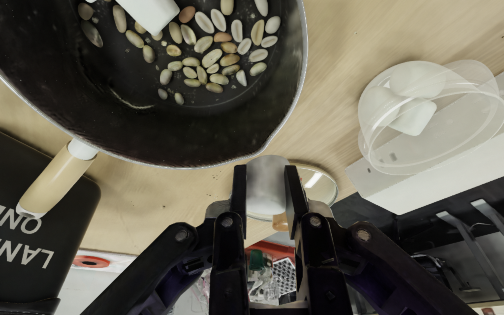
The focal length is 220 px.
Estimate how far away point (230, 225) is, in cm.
9.2
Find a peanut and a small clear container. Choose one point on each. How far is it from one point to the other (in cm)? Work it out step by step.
Peanut: pixel (205, 43), depth ≈ 17.3 cm
Small clear container: pixel (457, 96), depth ≈ 18.2 cm
Difference across the image ≈ 21.0 cm
Depth difference = 18.2 − 17.3 = 0.9 cm
Distance = √(difference across the image² + depth difference²) = √(21.0² + 0.9²) = 21.0 cm
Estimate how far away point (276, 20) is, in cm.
15.9
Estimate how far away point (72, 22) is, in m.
0.16
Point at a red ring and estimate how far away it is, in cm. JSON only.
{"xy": [81, 262], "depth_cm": 60.8}
